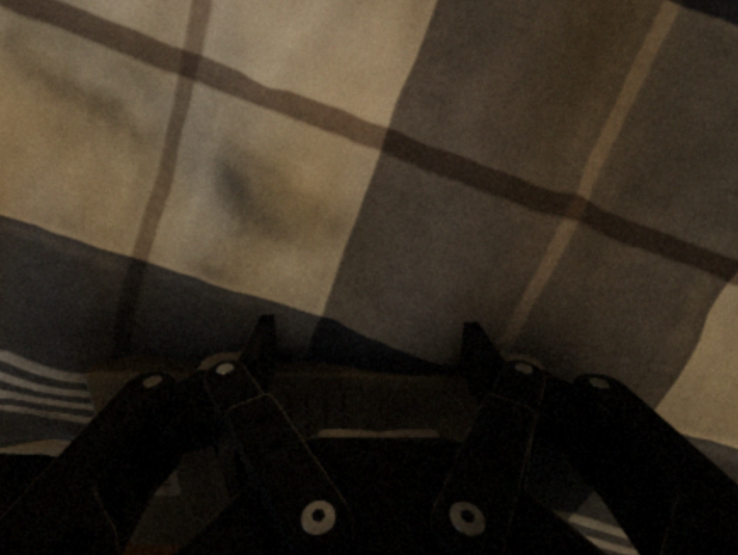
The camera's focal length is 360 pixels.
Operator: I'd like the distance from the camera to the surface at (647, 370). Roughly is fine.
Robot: 16 cm or so.
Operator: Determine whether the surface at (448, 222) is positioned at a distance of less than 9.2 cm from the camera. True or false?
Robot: false
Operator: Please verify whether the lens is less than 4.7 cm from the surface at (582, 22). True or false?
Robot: false
